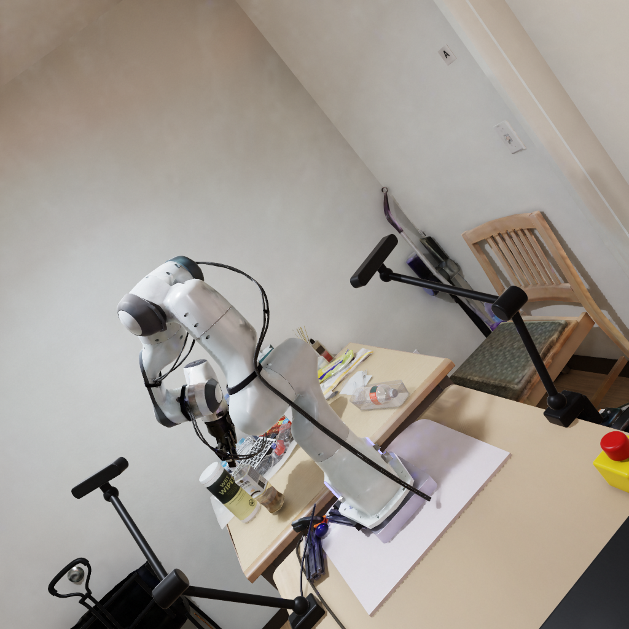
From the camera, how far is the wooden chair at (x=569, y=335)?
Approx. 6.3 feet
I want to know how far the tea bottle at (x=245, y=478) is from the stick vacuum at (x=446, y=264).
Approx. 4.9 feet
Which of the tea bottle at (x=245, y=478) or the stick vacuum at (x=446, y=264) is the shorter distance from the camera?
The tea bottle
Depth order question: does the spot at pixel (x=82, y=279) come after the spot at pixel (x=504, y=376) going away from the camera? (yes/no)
Yes
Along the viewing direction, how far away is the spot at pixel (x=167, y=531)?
Approx. 7.7 feet
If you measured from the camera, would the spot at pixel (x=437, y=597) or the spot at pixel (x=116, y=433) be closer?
The spot at pixel (x=437, y=597)
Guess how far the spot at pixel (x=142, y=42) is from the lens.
Approx. 7.5 feet
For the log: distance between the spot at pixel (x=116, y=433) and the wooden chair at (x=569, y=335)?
Approx. 6.1 feet
